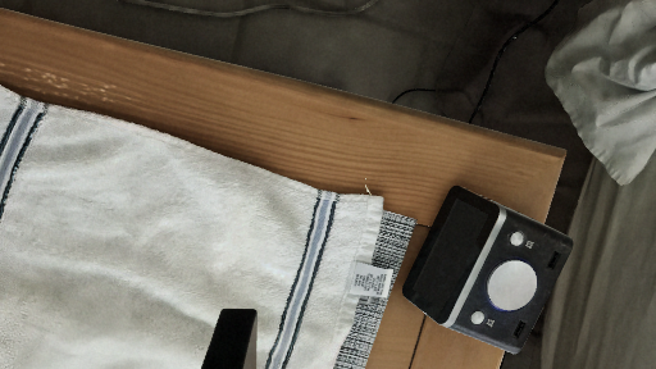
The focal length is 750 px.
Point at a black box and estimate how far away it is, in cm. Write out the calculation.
Position in the image: (515, 263)
Endpoints: (424, 240), (545, 301)
Size in pixels = sqrt((545 - 424)**2 + (301 - 240)**2) = 136 px
Real size ~ 10.1 cm
Depth = focal length * real size / size in pixels = 750 * 10.1 / 136 = 55.7 cm
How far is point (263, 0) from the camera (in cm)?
114.3
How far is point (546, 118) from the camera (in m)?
1.056
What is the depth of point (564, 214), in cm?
102.3
